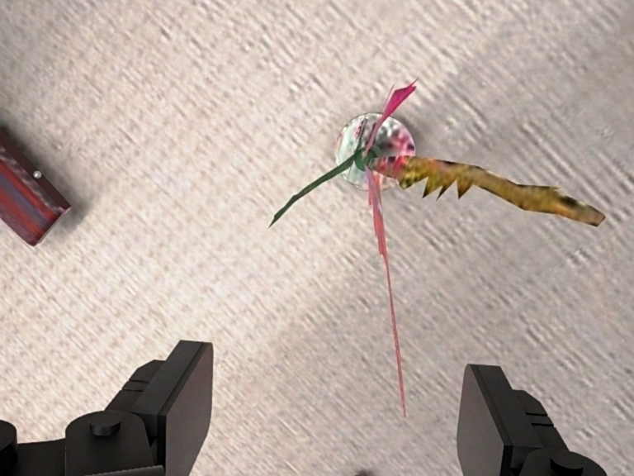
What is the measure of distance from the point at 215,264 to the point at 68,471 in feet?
0.912

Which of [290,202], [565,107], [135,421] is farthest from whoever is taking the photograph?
[565,107]

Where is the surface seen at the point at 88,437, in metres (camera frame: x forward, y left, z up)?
(0.105, 0.035, -0.031)

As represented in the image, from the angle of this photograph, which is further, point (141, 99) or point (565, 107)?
point (141, 99)

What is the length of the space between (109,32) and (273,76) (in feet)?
0.292

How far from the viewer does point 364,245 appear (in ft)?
1.161

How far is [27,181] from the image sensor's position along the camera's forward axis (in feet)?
1.138

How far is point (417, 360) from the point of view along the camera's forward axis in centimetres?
36.3

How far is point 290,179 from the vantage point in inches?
13.93

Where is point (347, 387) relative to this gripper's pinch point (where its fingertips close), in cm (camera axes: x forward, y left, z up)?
(22.2, -1.3, -4.6)

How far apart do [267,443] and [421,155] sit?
183 millimetres

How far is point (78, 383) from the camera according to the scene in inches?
15.80

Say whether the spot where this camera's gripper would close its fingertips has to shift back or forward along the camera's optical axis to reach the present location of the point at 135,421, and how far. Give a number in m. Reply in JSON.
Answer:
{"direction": "back", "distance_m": 0.039}

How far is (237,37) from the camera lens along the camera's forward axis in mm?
343

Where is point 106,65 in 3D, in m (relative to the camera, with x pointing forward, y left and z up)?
(0.357, 0.110, 0.090)

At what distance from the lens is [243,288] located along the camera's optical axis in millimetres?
373

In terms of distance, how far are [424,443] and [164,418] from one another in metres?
0.282

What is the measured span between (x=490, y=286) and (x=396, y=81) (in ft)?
0.371

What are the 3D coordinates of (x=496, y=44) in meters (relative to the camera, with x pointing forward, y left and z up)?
(0.323, -0.085, 0.091)

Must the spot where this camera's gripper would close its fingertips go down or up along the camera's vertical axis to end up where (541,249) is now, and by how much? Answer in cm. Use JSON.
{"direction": "up", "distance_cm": 2.9}

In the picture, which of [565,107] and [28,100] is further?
[28,100]

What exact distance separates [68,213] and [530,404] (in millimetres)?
308

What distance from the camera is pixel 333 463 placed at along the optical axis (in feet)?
1.260

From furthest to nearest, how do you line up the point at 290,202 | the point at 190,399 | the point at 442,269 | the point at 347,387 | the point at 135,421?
1. the point at 347,387
2. the point at 442,269
3. the point at 290,202
4. the point at 190,399
5. the point at 135,421

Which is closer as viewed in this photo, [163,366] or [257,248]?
[163,366]

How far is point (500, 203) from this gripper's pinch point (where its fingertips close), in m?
0.214

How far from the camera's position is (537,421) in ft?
0.428
